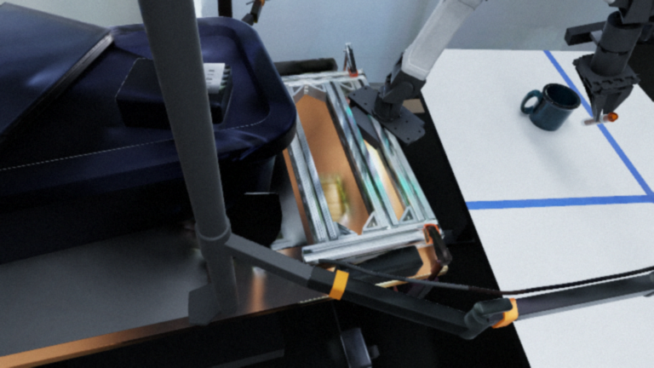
Need the closer of the spot at pixel <368, 89> and the spot at pixel <27, 207> to the camera. Answer: the spot at pixel <27, 207>
Need the closer of the spot at pixel <498, 100> and the spot at pixel <486, 177> to the camera. Answer: the spot at pixel <486, 177>
Need the closer of the dark green cup at <561, 106> and the spot at pixel <232, 72> to the camera. Answer: the spot at pixel <232, 72>
Camera distance of the spot at pixel <552, 238>? Answer: 0.938 m
Please give distance of the dark green cup at <561, 106> from the spot at pixel <368, 89>. Answer: 0.520 m
How far is the spot at pixel <584, 271> from me, looking through this camera? Answer: 0.894 m
Report the point-to-point distance between the spot at pixel <498, 100> and the spot at pixel <486, 177>. Answer: 0.319 m
